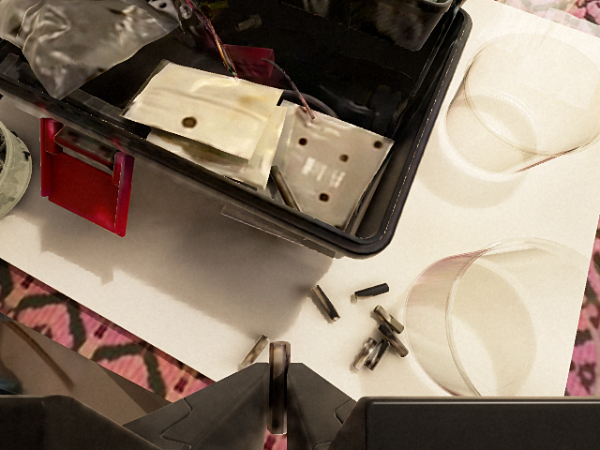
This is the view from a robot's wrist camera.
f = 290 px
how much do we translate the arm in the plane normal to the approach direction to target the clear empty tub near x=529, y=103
The move is 7.6 inches right and 6.1 inches up.
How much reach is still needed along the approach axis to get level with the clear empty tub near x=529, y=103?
The clear empty tub near x=529, y=103 is 5.4 inches ahead.
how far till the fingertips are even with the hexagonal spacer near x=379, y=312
Approximately 4.1 inches.
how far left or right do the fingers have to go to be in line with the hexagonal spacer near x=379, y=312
2.3 inches right to line up with the hexagonal spacer near x=379, y=312.
